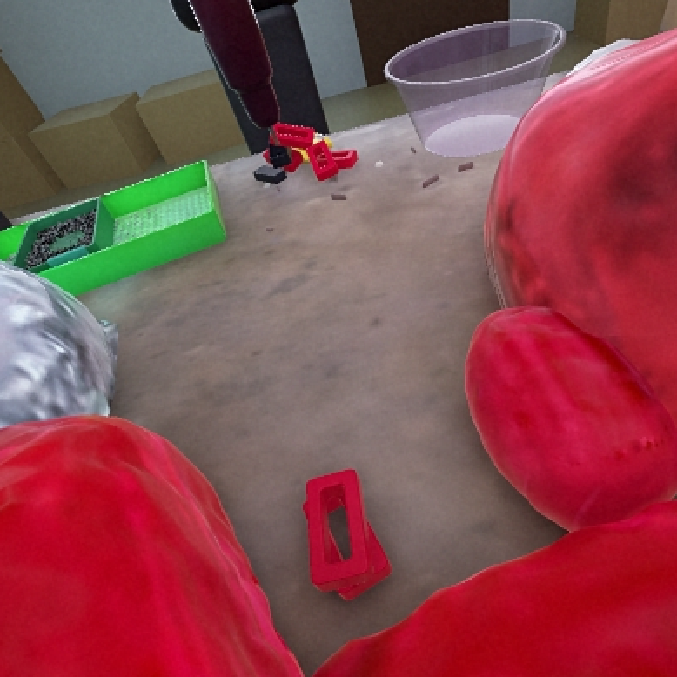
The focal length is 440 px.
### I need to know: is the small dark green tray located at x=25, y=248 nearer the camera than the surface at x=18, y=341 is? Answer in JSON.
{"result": false}

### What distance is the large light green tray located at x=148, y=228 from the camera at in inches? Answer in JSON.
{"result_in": 19.3}

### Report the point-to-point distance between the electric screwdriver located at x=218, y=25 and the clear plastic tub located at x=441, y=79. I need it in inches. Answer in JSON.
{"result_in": 11.2}

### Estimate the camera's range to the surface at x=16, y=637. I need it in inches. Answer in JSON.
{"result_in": 3.8}

